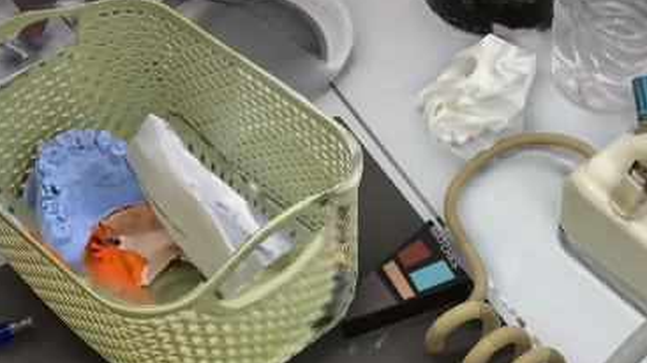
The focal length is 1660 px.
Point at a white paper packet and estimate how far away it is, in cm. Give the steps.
Location: (171, 196)
Edges: (158, 218), (207, 169)
Apparent size = √((207 - 158)² + (218 - 169)²) = 69 px
Actual size ≈ 3.0 cm
Depth = focal length · actual size / apparent size = 1660 · 3.0 / 69 = 72.2 cm
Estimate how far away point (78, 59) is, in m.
0.739
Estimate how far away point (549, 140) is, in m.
0.786
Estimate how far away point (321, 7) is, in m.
0.847
